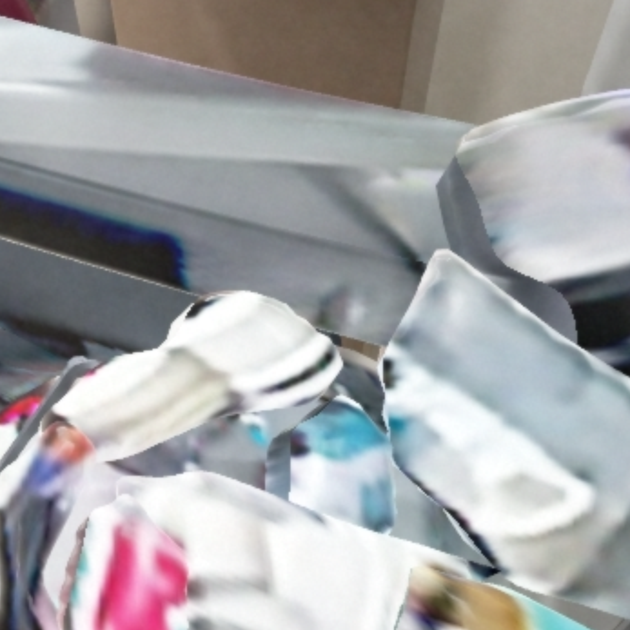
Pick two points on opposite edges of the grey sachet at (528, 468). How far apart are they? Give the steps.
Actual span ≈ 5.3 cm
Endpoints: (475, 550), (600, 359)
Span in pixels = √((600 − 475)² + (550 − 359)²) = 228 px
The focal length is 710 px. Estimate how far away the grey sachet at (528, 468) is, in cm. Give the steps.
Distance from the camera = focal length × actual span ÷ span in pixels = 710 × 5.3 ÷ 228 = 16.5 cm
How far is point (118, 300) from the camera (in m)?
0.397
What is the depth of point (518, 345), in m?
0.173
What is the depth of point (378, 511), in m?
0.165
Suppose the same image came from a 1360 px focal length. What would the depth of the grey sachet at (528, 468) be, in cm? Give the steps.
Distance from the camera = focal length × actual span ÷ span in pixels = 1360 × 5.3 ÷ 228 = 31.6 cm
